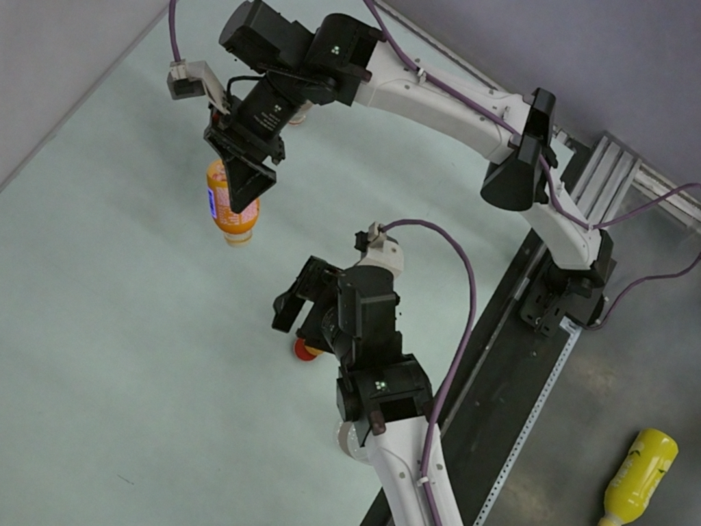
Q1. Give me the range from the camera to the orange bottle @ column 237, row 224.
A1. 788 millimeters

Q2. Which is the more faraway one, point column 660, row 177 or point column 4, row 348?
A2. point column 660, row 177

Q3. how much further is point column 611, row 449 than point column 22, row 427 from the cam
A3. 175 millimeters

Q4. Which lies at a shorter distance from the camera: point column 543, row 316 or point column 537, row 220?
A4. point column 537, row 220

Q5. How far off is point column 313, row 442 from whoever took this picture?
A5. 898 millimeters

